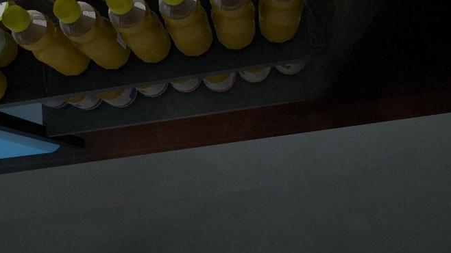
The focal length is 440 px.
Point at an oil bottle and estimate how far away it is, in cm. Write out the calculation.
Position in the image: (93, 40)
Edges: (76, 45), (104, 17)
Size in the image = sqrt((104 - 76)^2 + (45 - 17)^2) = 40 px
Actual size: about 5.7 cm
Depth = focal length * actual size / size in the image = 440 * 5.7 / 40 = 62.7 cm
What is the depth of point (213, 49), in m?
0.716
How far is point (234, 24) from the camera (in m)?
0.610
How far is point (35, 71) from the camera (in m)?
0.750
